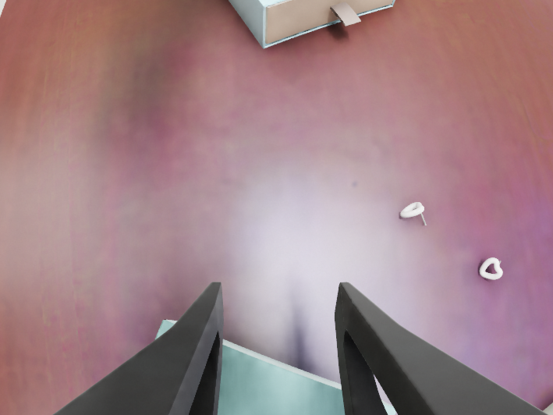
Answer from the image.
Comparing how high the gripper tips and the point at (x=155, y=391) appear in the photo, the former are higher.
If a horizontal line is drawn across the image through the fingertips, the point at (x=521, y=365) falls below it.
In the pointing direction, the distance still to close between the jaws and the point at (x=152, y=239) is 2.5 in.
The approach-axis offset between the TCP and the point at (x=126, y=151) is 3.8 in.
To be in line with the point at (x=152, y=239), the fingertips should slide 2.2 in to the left.
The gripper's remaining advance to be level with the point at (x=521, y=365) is 0.6 in.
